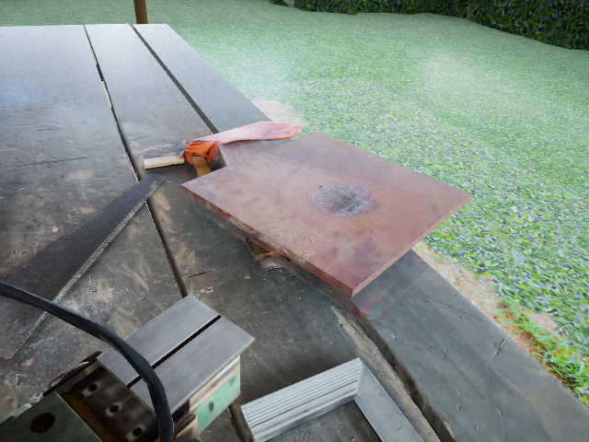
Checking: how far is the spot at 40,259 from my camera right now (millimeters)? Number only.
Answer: 644
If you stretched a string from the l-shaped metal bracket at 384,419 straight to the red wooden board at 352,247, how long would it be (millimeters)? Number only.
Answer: 231
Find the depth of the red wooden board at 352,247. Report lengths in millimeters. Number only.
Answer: 622
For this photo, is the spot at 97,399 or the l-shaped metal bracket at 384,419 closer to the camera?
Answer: spot at 97,399
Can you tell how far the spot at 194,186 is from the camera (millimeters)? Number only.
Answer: 737
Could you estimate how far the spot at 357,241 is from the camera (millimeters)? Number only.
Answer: 634
